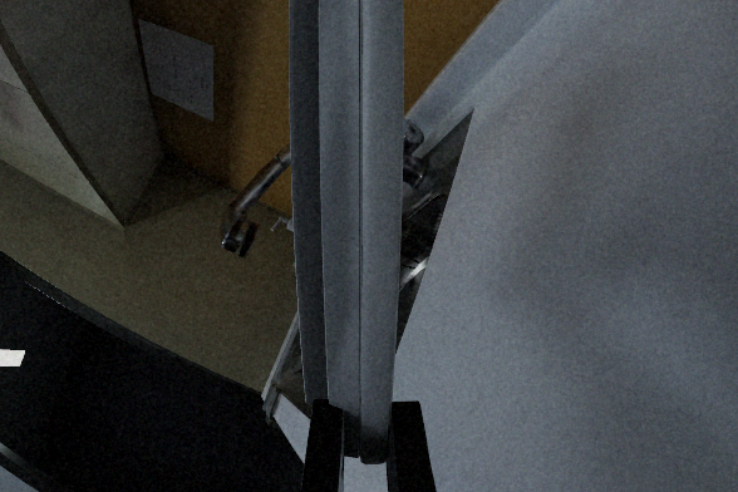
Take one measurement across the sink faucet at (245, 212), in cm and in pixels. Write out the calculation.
Real span ≈ 16.0 cm
Opposite edges: (228, 251), (270, 160)
Span in the image = √((270 − 228)² + (251 − 160)²) = 100 px
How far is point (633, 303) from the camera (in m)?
0.141
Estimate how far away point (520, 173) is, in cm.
29.2
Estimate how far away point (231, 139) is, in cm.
101.8
